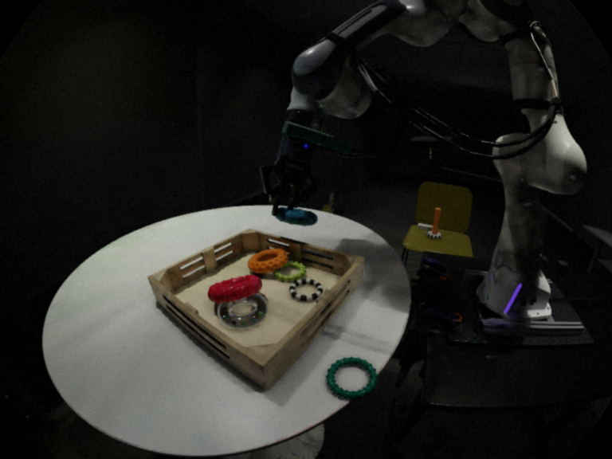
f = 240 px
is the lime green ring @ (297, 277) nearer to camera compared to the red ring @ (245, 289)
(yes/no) no
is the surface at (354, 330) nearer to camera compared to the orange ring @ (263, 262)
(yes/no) yes
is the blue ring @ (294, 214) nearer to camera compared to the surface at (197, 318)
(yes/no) no
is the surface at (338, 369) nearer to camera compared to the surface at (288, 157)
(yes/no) yes
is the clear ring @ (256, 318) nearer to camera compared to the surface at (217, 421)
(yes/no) no
